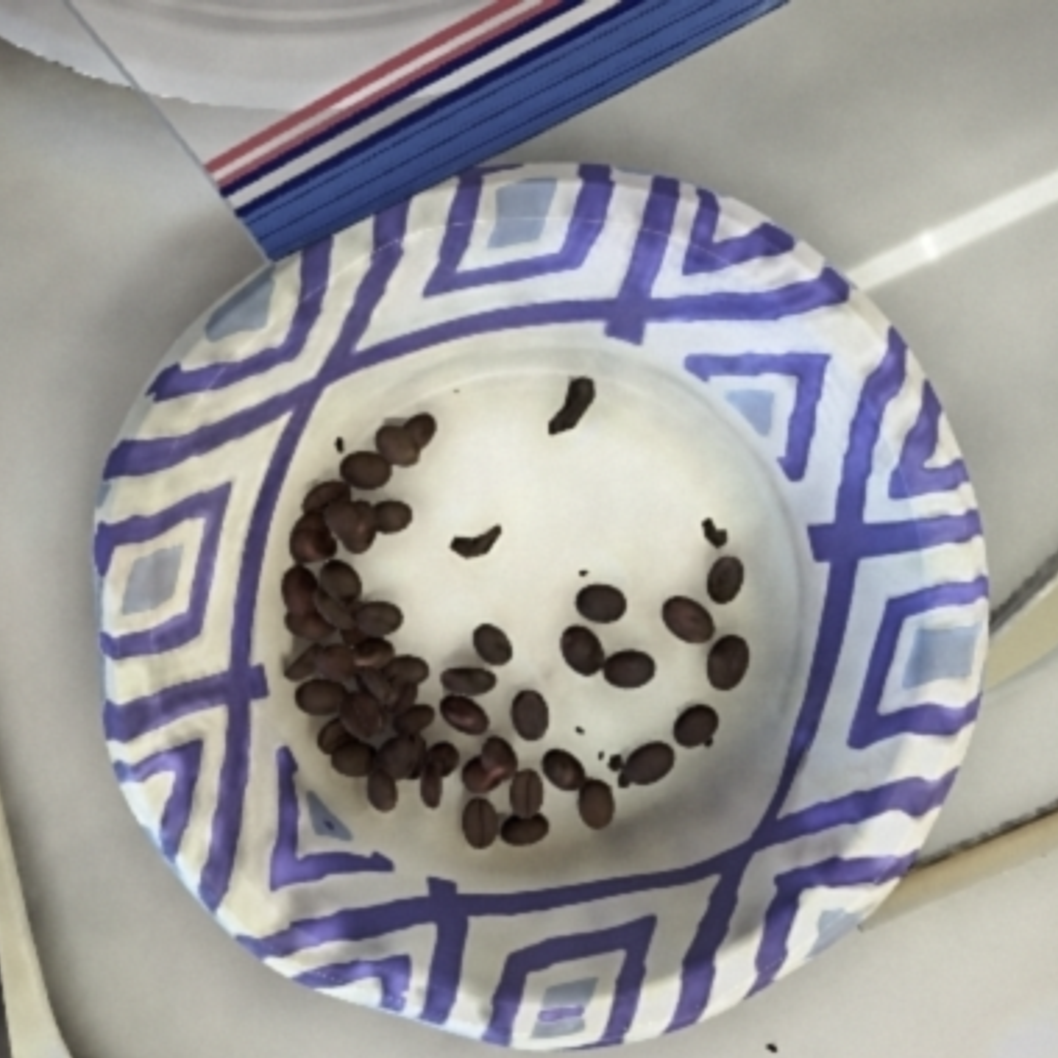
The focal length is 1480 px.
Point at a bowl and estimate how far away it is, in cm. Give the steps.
Pixel: (611, 332)
Edge pixels: (130, 807), (948, 425)
Apparent span = √((948 - 130)² + (807 - 425)²) = 903 px
Real span ≈ 15.1 cm
Depth = focal length × real span / apparent span = 1480 × 15.1 / 903 = 24.7 cm
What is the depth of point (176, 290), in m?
0.28
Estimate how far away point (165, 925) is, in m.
0.29
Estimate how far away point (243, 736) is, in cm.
27.1
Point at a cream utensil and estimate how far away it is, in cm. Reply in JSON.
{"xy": [1028, 638], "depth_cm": 28.2}
